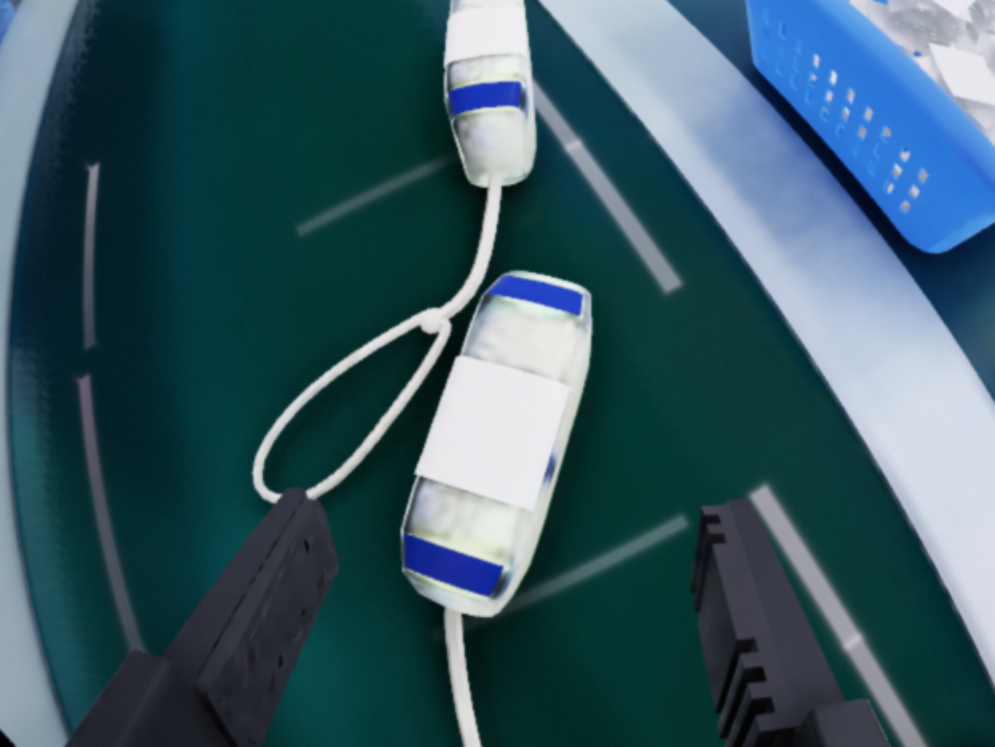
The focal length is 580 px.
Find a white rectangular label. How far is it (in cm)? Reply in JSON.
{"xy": [473, 448], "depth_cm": 12.1}
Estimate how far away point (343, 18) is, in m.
0.241
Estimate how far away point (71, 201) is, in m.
0.205
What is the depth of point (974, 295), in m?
0.172
